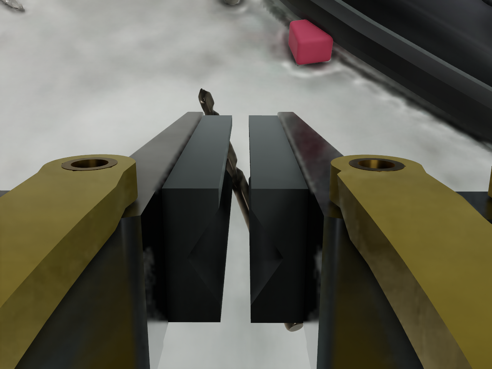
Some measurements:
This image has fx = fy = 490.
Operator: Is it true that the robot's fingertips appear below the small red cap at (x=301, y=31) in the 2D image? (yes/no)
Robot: Yes.
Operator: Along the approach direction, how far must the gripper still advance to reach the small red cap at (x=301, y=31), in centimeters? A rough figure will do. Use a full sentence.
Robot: Moving straight along its axis, the tool tip reaches the level of the small red cap at (x=301, y=31) after 12 centimeters.
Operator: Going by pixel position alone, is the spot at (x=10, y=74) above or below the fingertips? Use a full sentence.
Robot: The spot at (x=10, y=74) appears above the fingertips in the 2D image.
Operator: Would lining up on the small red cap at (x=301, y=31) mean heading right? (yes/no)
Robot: Yes
